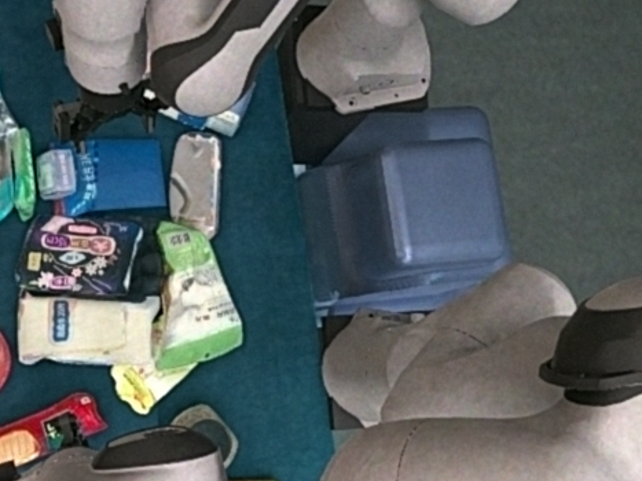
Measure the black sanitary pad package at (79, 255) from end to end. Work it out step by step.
True size ≈ 15.3 cm
Opposite edges: (22, 250), (133, 260)
Apparent size = √((133 - 22)² + (260 - 250)²) = 111 px
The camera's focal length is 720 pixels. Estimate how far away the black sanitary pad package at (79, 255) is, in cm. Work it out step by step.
Depth = focal length × true size / apparent size = 720 × 15.3 / 111 = 99.2 cm
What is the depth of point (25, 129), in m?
1.015
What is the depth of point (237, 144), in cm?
112.0
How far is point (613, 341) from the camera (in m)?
0.404
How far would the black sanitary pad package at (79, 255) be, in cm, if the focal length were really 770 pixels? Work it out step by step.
Depth = focal length × true size / apparent size = 770 × 15.3 / 111 = 106.1 cm
